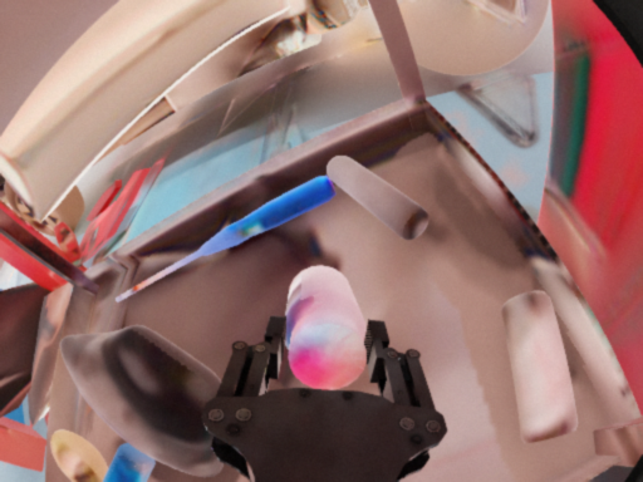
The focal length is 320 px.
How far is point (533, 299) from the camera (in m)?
0.18
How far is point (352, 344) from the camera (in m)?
0.15
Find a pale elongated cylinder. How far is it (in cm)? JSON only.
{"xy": [539, 397], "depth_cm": 14.7}
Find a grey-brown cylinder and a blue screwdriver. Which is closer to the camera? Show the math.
Grey-brown cylinder: pixel (386, 201), depth ≈ 28.9 cm
Blue screwdriver: pixel (315, 187), depth ≈ 34.8 cm
Depths: 28.9 < 34.8
Answer: grey-brown cylinder
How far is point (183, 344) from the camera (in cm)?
33.6
